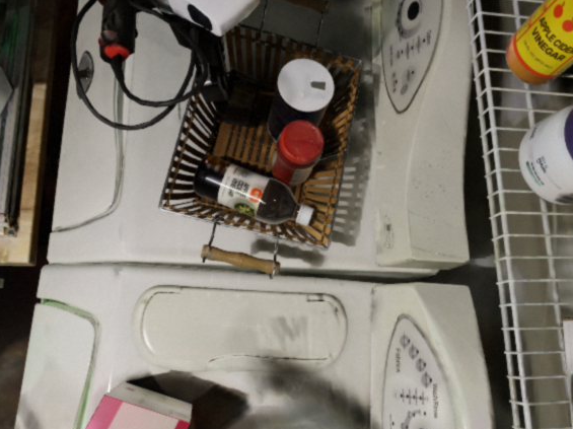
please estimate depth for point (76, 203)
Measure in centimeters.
Approximately 79.5 centimeters.

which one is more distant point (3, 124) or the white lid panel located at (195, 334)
Point (3, 124).

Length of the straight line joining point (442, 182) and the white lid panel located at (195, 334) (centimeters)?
Approximately 47.1 centimeters.

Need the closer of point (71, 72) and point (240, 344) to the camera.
Point (240, 344).

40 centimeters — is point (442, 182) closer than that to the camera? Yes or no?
No.

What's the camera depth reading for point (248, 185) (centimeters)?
Approximately 70.6 centimeters.

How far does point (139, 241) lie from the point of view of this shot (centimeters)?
Approximately 74.0 centimeters.

